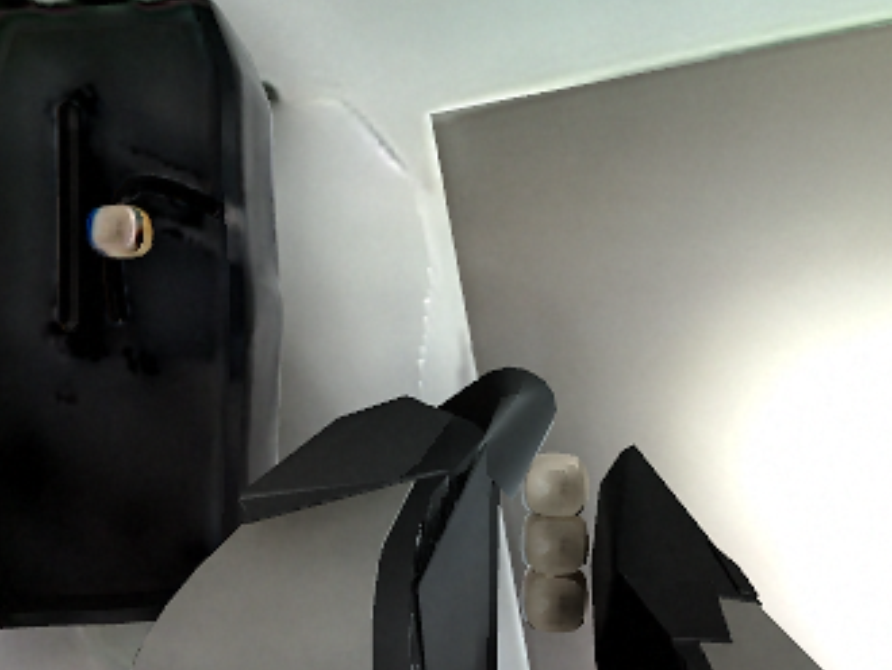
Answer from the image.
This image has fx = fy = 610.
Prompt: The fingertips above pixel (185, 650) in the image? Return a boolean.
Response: True.

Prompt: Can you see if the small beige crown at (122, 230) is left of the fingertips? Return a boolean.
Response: true

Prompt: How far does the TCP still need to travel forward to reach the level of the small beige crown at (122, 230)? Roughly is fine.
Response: Estimated 0.03 m.

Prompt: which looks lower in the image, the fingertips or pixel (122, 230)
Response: The fingertips are lower in the image.

